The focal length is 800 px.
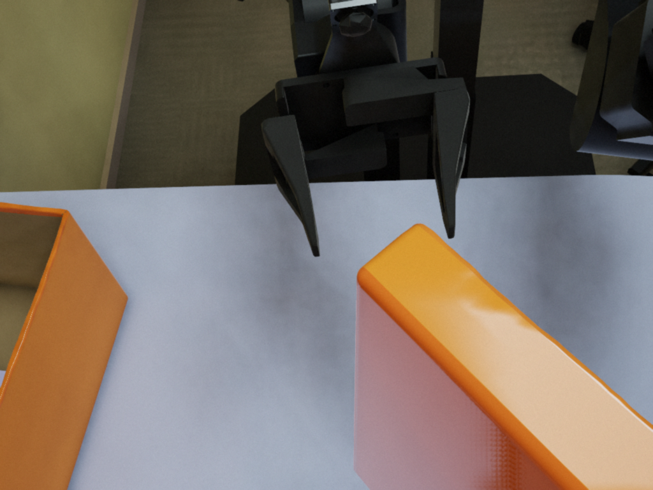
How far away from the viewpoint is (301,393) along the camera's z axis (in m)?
0.687

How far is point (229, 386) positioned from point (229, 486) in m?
0.086

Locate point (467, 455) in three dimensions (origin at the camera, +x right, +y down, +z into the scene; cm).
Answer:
(5.5, 8.3, 31.3)

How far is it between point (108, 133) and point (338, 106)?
4.344 feet

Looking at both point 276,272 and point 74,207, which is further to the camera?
point 74,207

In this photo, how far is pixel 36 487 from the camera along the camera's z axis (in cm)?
60.7

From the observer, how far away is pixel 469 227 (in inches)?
29.67

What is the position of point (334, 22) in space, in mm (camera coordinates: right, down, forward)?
(4, -119, 429)

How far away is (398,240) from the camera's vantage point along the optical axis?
0.305 metres

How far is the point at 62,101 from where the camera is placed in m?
1.486

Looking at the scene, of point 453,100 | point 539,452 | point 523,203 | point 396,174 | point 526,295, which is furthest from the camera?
point 396,174

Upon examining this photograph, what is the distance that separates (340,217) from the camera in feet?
2.534

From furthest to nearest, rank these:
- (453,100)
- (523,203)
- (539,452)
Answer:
1. (523,203)
2. (453,100)
3. (539,452)

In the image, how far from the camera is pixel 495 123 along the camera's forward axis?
138.5 cm

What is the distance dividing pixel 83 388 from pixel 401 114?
1.233ft

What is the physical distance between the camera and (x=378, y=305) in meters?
0.297

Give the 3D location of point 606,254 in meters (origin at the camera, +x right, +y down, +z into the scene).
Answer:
(0.255, 0.009, 0.726)

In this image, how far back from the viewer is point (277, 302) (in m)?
0.733

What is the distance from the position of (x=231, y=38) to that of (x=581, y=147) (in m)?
1.471

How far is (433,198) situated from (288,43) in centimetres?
119.7

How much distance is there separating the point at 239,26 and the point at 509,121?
81.1cm

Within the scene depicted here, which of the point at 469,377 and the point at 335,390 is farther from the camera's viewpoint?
the point at 335,390

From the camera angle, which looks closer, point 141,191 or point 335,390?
point 335,390
